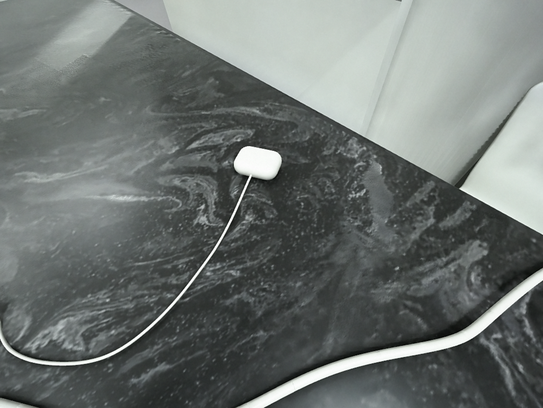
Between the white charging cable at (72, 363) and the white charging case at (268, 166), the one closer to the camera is the white charging cable.
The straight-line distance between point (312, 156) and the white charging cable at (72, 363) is 33.1 centimeters.
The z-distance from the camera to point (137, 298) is 23.1 centimeters.
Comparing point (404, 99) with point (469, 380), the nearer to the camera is point (469, 380).
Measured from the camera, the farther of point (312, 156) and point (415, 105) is point (415, 105).
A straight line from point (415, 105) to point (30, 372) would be 68.9 centimeters long.
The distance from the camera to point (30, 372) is 19.9 centimeters.
